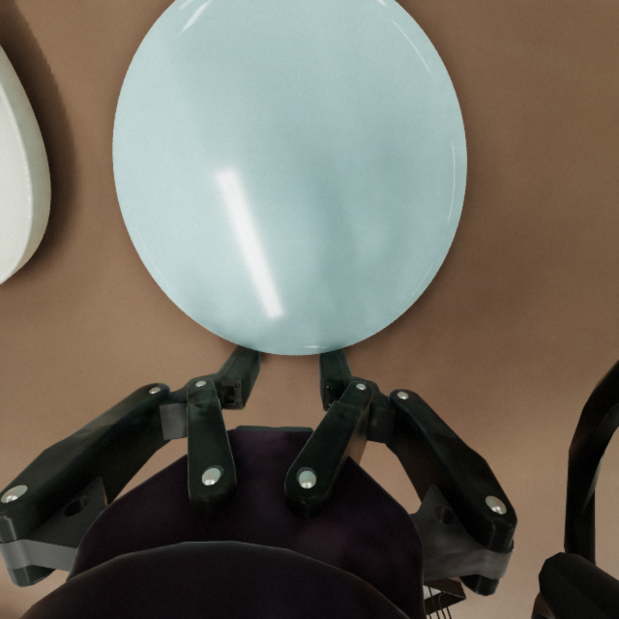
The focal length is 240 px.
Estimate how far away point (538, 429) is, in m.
0.21
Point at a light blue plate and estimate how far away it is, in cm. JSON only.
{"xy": [359, 152], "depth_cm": 10.5}
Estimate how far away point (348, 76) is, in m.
0.09
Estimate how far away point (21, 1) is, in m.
0.10
